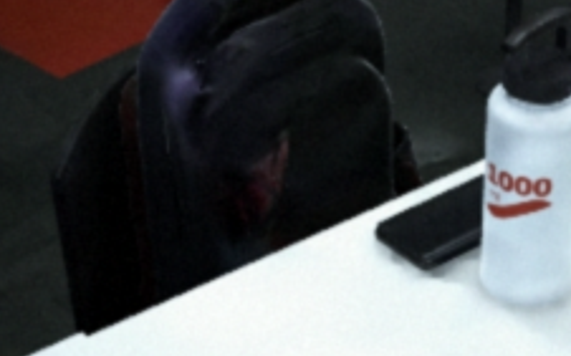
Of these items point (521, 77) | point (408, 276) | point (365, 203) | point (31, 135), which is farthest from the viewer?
point (31, 135)

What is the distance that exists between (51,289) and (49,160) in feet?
1.391

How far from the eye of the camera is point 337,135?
5.575ft

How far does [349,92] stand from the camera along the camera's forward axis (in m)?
1.688

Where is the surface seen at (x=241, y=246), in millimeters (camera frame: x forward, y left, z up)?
(1701, 46, -71)

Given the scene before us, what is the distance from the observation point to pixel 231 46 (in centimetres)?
162.5

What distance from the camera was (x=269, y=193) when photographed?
1.673 metres

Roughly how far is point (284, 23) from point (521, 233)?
0.343 metres

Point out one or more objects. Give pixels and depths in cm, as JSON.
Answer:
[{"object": "black bottle lid", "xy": [534, 82], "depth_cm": 141.6}, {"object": "black calculator cover", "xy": [430, 231], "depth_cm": 161.2}, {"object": "white water bottle", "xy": [549, 160], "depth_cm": 144.6}]

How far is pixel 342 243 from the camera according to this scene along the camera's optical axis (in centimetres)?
163.3

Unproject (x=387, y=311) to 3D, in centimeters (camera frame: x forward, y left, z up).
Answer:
(153.8, -9.6, -12.6)

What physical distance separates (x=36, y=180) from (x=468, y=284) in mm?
1683

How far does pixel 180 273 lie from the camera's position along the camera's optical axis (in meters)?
1.787

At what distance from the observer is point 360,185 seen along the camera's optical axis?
5.722 feet

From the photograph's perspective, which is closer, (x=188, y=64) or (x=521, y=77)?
(x=521, y=77)

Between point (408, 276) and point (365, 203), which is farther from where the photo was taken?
point (365, 203)

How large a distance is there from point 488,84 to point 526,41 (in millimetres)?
1949

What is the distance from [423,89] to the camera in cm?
335.6
